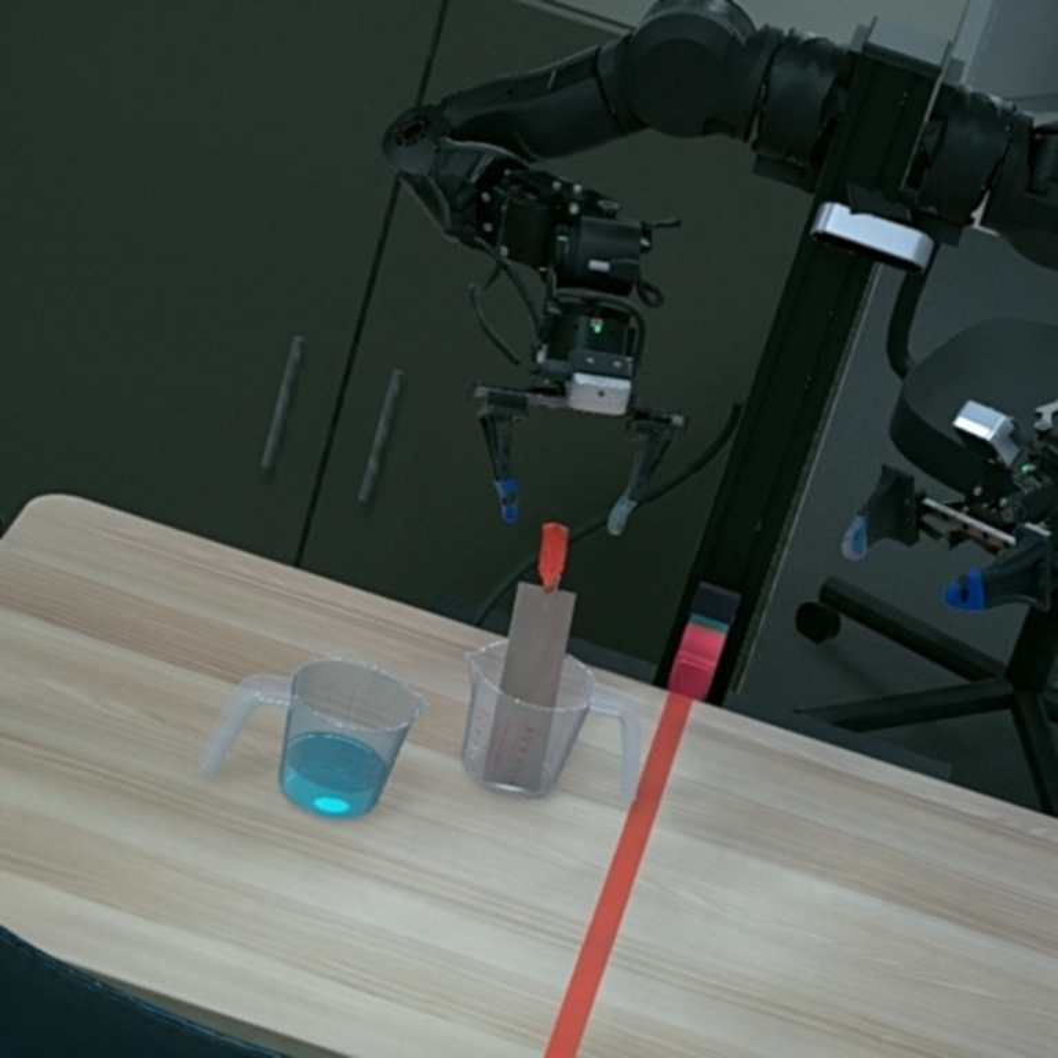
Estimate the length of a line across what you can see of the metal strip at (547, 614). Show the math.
Real span: about 4.4 cm
Opposite edges: (514, 608), (571, 619)
Span in pixels = sqrt((571 - 514)^2 + (619 - 608)^2) = 58 px
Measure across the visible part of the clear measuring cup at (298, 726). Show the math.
Real span: about 12.7 cm
Opposite edges: (231, 693), (390, 772)
Span in pixels = sqrt((390 - 231)^2 + (772 - 693)^2) = 178 px
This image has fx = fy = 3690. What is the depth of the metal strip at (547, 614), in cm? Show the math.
Distance from the camera = focal length * real span / span in pixels = 3690 * 4.4 / 58 = 279.9 cm
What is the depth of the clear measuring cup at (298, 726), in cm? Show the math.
Distance from the camera = focal length * real span / span in pixels = 3690 * 12.7 / 178 = 263.3 cm
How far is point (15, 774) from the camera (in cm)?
258.3
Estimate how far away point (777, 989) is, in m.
2.60
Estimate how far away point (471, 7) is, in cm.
336.2
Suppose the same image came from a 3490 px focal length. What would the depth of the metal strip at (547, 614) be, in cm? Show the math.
Distance from the camera = focal length * real span / span in pixels = 3490 * 4.4 / 58 = 264.8 cm
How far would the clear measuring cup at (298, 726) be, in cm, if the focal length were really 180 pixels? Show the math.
Distance from the camera = focal length * real span / span in pixels = 180 * 12.7 / 178 = 12.8 cm
